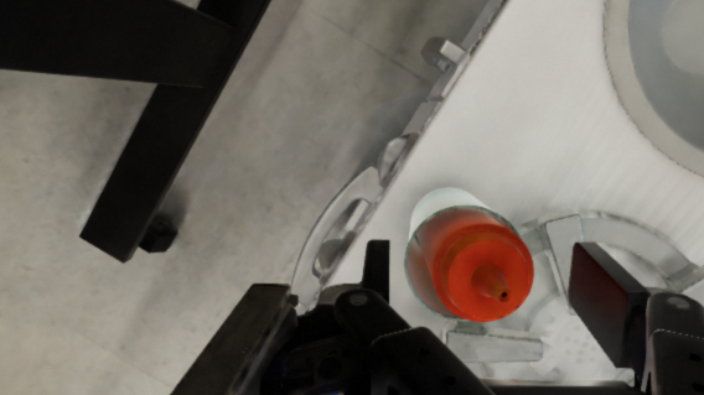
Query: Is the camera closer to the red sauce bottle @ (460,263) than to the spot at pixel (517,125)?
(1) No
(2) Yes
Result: (2)
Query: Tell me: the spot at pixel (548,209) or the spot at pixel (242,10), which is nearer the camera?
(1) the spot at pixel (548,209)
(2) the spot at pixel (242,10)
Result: (1)
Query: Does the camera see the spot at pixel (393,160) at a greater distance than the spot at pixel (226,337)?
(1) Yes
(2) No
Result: (1)
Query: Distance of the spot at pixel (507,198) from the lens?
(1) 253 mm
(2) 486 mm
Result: (1)
